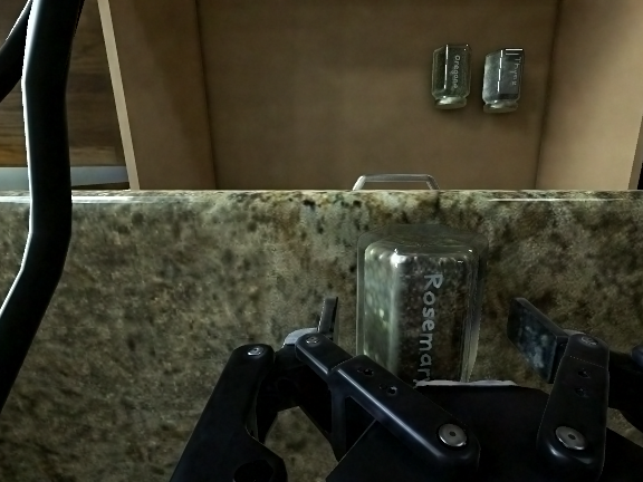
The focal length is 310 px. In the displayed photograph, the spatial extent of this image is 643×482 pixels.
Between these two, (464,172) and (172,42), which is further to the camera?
(464,172)

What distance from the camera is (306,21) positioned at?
54.6 centimetres

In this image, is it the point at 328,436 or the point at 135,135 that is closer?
the point at 328,436

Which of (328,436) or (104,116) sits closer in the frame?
(328,436)

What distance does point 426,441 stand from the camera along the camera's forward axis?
63 millimetres

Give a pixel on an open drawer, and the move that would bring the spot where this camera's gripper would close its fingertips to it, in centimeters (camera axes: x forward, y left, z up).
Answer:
(387, 179), offset (11.2, -0.8, 9.0)

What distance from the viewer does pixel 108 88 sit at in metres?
1.12

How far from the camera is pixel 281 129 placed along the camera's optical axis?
0.59 metres

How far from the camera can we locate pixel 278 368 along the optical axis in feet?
0.35

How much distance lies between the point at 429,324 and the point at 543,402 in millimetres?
53

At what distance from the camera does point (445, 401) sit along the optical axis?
0.266ft

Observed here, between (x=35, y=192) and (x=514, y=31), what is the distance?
69.1 cm

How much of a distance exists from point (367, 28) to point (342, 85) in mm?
103

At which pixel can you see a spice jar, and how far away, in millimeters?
(458, 59), 472 millimeters

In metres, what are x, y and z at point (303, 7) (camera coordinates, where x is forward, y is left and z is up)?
(0.541, 0.024, 0.403)

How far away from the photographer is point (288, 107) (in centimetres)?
58.3

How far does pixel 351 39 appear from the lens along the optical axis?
1.777 feet

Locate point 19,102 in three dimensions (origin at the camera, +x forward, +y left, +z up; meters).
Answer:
(1.166, 0.969, 0.456)
